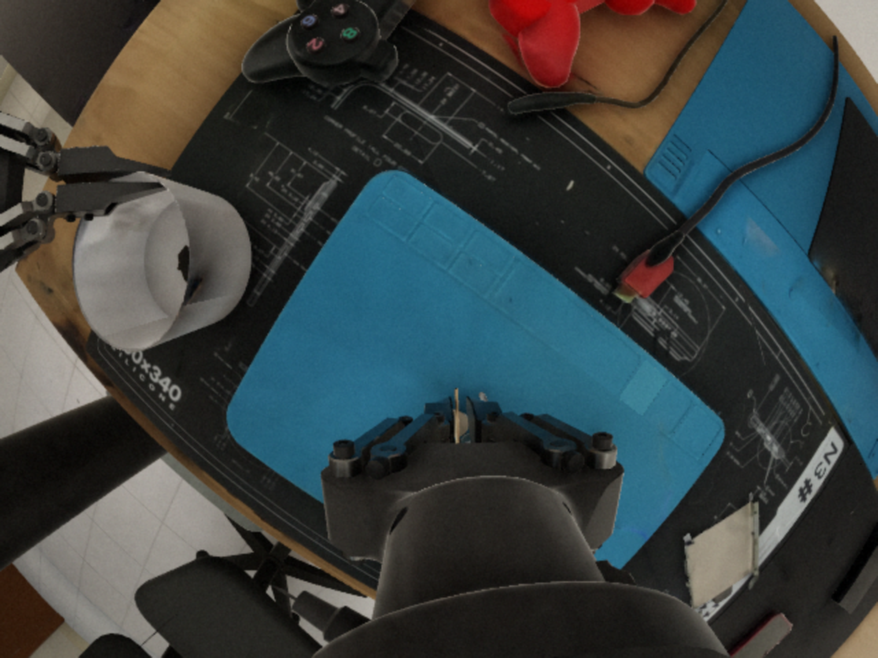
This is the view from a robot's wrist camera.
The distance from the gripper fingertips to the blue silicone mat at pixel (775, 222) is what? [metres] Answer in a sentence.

The gap from the gripper tips to the blue silicone mat at pixel (775, 222) is around 0.268 meters.

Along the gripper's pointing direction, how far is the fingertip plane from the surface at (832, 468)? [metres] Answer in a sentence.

Ignoring sideways offset, the surface at (832, 468) is ahead of the fingertips along the tool axis by 0.009 meters.

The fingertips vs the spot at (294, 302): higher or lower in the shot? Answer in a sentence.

In the shot, the fingertips appear lower than the spot at (294, 302).

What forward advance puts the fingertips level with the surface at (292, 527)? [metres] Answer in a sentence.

The gripper's remaining advance to be level with the surface at (292, 527) is 0.010 meters.

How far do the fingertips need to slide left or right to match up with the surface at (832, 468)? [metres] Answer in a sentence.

Centering the tool tip on the surface at (832, 468) calls for a sideways translation of 0.368 meters right.

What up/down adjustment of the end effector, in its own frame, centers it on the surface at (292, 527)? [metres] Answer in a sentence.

The up/down offset of the surface at (292, 527) from the tool axis, in gripper coordinates, is 0.099 meters down.

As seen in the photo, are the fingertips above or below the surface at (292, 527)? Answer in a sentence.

In the photo, the fingertips are above the surface at (292, 527).

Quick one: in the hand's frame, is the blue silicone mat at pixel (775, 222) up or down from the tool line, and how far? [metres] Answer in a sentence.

The up/down offset of the blue silicone mat at pixel (775, 222) from the tool axis, in gripper coordinates, is 0.120 meters up.

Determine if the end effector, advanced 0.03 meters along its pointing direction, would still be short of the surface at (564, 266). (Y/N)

N.

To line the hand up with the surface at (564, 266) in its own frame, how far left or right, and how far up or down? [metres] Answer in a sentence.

To line the gripper up with the surface at (564, 266) in its own frame, it should move 0.063 meters right and 0.077 meters up.

